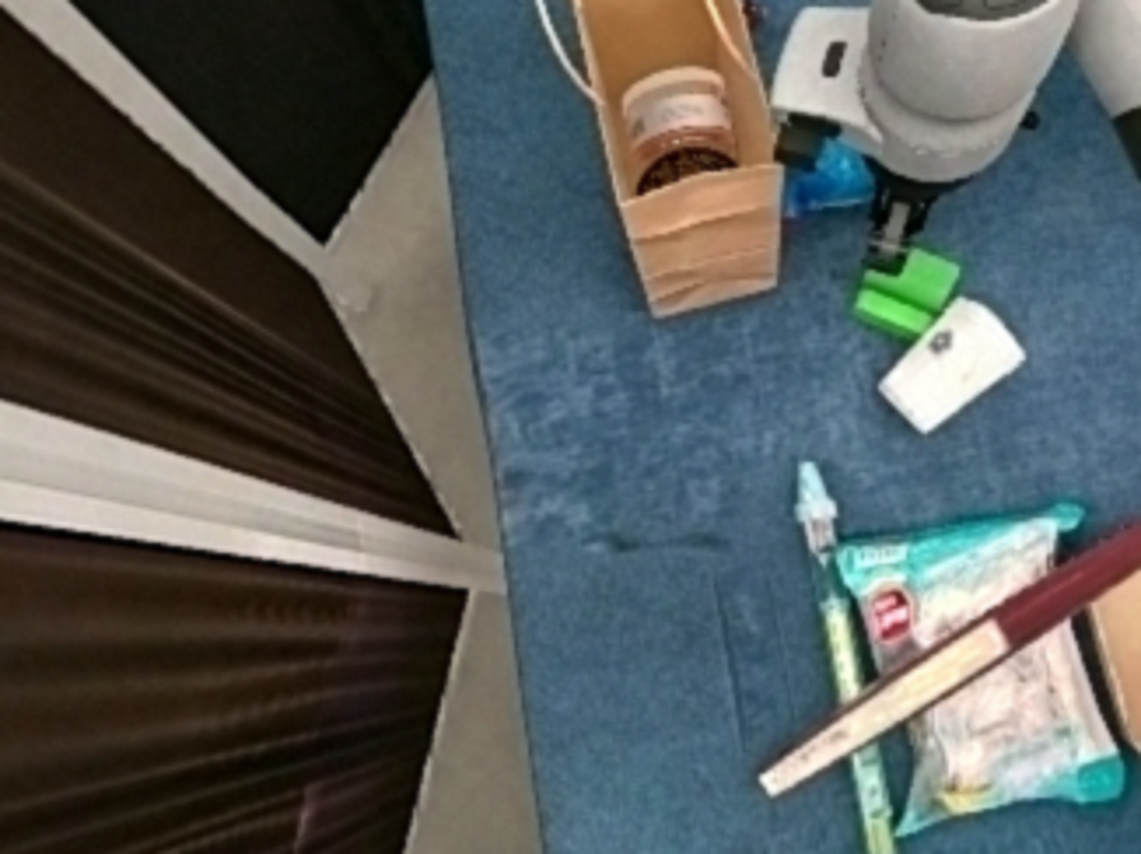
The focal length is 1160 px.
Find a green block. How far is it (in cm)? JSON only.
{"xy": [887, 295], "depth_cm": 92.3}
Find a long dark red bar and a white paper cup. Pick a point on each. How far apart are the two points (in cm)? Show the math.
Long dark red bar: at (918, 673), depth ≈ 82.8 cm
White paper cup: at (971, 365), depth ≈ 87.1 cm
Gap in the image plane ≈ 22.4 cm
Depth gap = 87.1 − 82.8 = 4.3 cm
Straight-line distance = √(gap in the image plane² + depth gap²) = √(22.4² + 4.3²) = 22.8 cm
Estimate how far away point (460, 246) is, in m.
1.030
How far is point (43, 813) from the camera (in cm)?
63.9
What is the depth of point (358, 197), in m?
1.638
